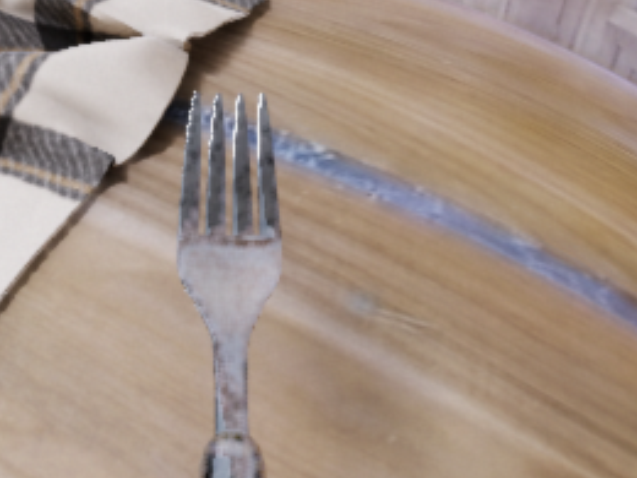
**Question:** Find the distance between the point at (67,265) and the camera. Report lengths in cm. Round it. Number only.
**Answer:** 21

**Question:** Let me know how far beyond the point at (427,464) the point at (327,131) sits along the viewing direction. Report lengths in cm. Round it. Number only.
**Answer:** 11

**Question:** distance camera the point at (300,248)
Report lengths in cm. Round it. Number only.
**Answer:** 23

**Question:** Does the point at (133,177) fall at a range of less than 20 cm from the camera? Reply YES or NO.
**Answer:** NO

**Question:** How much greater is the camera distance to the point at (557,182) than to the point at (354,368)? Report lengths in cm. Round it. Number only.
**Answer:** 9

